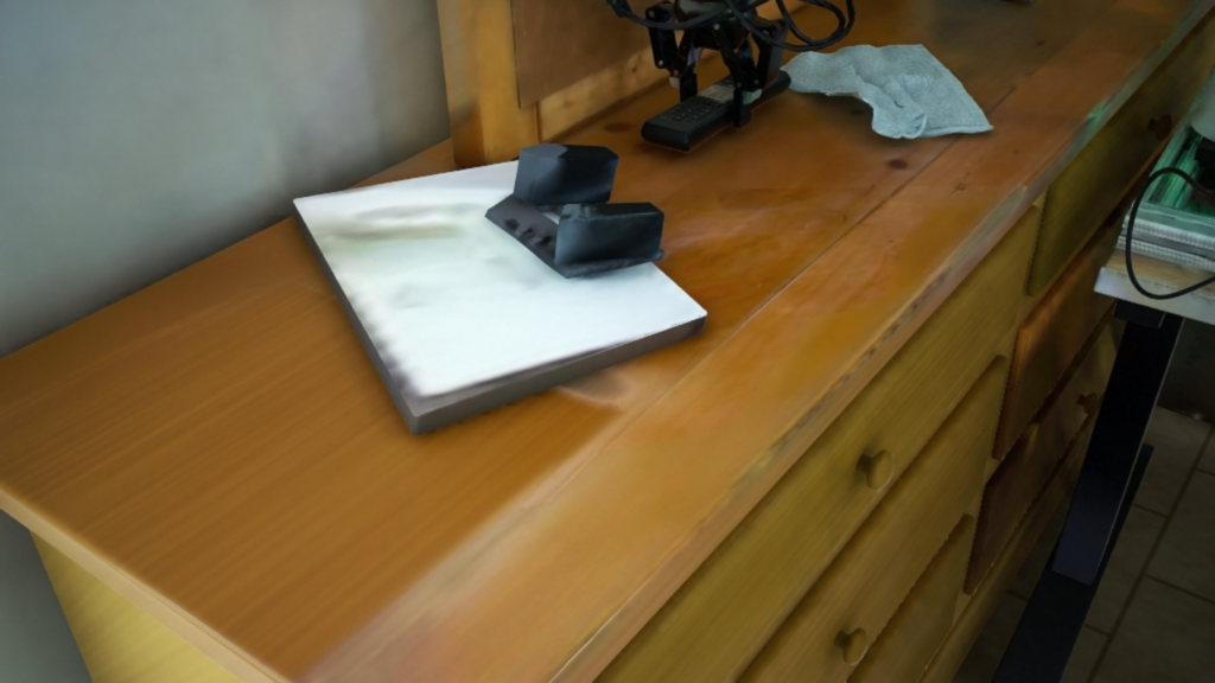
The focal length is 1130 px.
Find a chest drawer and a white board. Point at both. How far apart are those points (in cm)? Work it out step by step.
Chest drawer: pixel (864, 574), depth ≈ 102.1 cm
White board: pixel (504, 326), depth ≈ 77.6 cm
Offset across the image ≈ 37.4 cm
Depth offset = 102.1 - 77.6 = 24.5 cm
Straight-line distance = sqrt(offset across the image^2 + depth offset^2) = sqrt(37.4^2 + 24.5^2) = 44.7 cm
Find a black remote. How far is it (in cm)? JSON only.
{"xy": [701, 119], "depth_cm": 103.6}
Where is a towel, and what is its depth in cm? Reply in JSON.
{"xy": [933, 102], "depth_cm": 111.6}
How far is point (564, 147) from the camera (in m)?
0.90
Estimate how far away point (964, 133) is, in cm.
106.4
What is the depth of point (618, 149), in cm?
105.3
